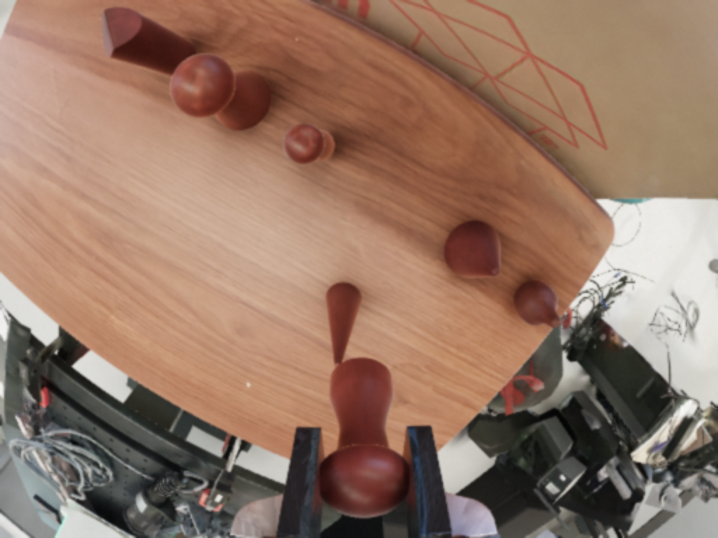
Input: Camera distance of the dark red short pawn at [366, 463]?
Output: 0.077 m
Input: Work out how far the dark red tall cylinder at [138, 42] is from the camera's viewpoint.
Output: 0.114 m
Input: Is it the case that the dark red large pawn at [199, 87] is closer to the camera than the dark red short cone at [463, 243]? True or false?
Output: true
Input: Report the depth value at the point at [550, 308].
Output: 0.198 m
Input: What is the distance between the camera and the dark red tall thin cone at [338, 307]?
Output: 0.199 m
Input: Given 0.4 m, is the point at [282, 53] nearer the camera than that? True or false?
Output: true
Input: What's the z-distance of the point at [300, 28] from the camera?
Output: 0.168 m
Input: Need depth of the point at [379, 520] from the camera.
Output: 0.754 m
